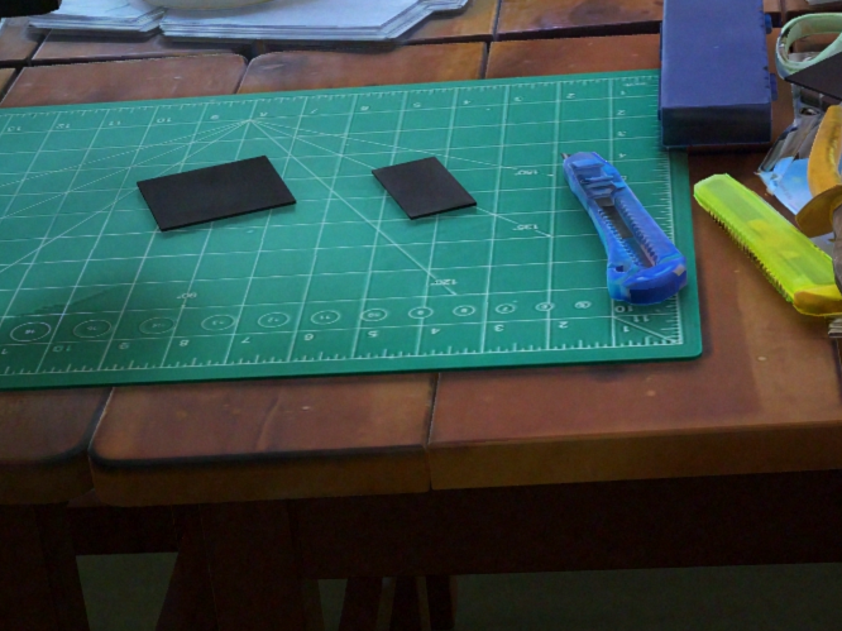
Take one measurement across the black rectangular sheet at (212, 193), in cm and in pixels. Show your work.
Physical size ~ 6.3 cm
Edge pixels: (147, 207), (281, 179)
Size in pixels = sqrt((281 - 147)**2 + (207 - 179)**2) = 137 px
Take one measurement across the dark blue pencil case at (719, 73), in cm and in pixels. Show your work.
Physical size ~ 5.3 cm
Edge pixels: (661, 73), (774, 73)
Size in pixels = 774 - 661 = 113 px
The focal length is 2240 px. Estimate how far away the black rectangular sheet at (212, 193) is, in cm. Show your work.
Distance = focal length * physical size / size in pixels = 2240 * 6.3 / 137 = 103.0 cm
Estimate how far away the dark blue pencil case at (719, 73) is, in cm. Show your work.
Distance = focal length * physical size / size in pixels = 2240 * 5.3 / 113 = 105.1 cm
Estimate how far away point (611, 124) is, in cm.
105.8
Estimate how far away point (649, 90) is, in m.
1.09
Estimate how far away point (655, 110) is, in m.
1.07
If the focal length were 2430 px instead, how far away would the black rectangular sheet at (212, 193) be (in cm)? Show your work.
Distance = focal length * physical size / size in pixels = 2430 * 6.3 / 137 = 111.7 cm
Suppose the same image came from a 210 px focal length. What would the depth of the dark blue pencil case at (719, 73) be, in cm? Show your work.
Distance = focal length * physical size / size in pixels = 210 * 5.3 / 113 = 9.8 cm
